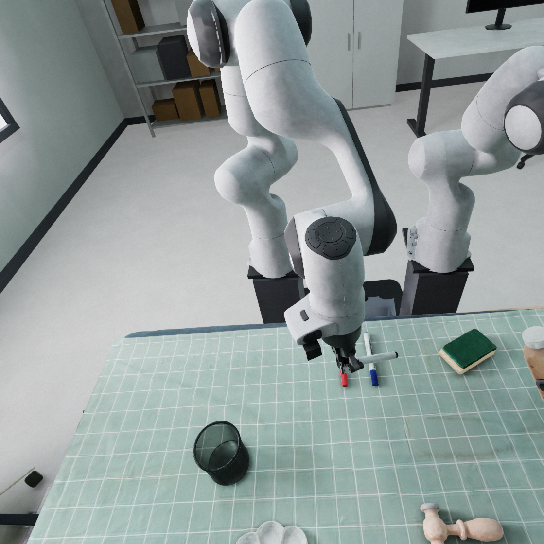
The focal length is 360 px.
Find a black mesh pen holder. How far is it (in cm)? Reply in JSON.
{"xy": [223, 464], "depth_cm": 72.1}
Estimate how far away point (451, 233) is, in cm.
95.1
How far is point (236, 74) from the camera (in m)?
0.706
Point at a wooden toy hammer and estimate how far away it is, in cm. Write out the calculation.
Location: (438, 532)
Endpoints: (424, 533), (485, 518)
Size in the image = sqrt((485 - 424)^2 + (533 - 518)^2) = 63 px
True size ≈ 10.6 cm
Distance from the camera = focal length * true size / size in the image = 360 * 10.6 / 63 = 60.6 cm
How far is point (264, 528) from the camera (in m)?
0.630
